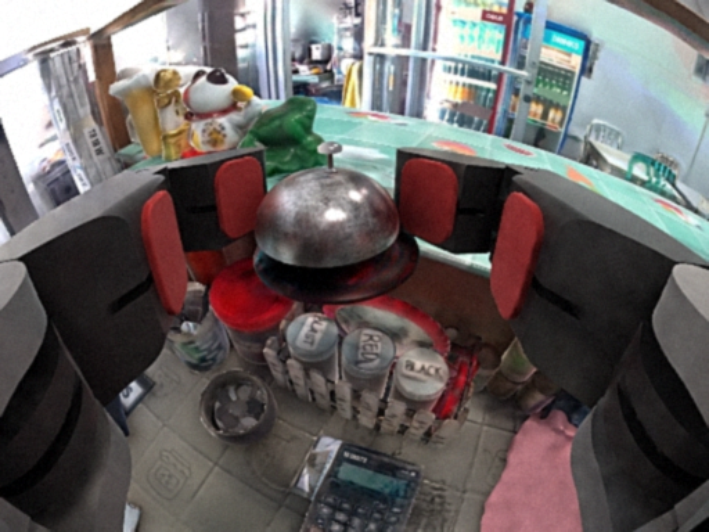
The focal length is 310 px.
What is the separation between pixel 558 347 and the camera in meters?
0.061

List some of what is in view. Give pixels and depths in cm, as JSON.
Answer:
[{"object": "silver call bell", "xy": [302, 251], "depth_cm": 11.0}]

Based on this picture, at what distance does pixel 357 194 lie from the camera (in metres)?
0.115

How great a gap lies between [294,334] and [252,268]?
13.2 centimetres

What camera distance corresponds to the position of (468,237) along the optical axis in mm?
120

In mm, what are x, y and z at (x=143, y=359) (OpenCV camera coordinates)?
(-54, 24, 63)

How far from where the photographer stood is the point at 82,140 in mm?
337

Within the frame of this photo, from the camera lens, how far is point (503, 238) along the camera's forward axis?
87mm

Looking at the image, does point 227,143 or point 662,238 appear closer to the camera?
point 662,238

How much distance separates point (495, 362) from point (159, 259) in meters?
0.389

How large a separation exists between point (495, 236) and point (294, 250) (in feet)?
0.280

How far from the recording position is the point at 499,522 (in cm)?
24.1

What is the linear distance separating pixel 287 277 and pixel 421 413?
224 mm

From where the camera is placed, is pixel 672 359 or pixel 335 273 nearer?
pixel 672 359

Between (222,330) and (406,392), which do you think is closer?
(406,392)

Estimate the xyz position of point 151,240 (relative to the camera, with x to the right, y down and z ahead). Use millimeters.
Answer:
(-50, -6, 64)

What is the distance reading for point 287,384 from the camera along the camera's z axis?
1.213 ft

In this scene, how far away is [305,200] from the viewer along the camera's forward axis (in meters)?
0.111
